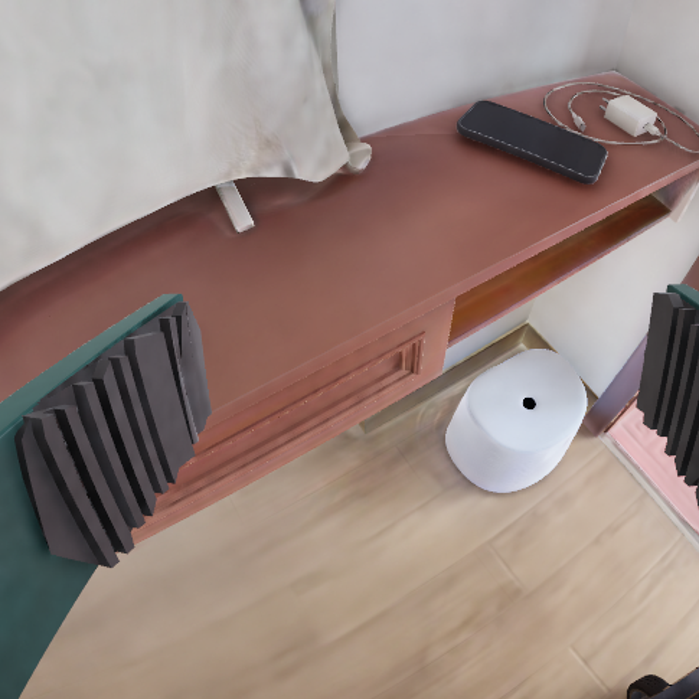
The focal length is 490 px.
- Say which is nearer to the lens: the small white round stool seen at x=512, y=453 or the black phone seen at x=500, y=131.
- the black phone
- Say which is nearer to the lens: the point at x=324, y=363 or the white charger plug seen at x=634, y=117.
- the point at x=324, y=363
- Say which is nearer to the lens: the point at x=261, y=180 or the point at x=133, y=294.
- the point at x=133, y=294
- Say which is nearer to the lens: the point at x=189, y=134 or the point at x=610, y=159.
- the point at x=189, y=134
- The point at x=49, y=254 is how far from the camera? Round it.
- approximately 39 centimetres
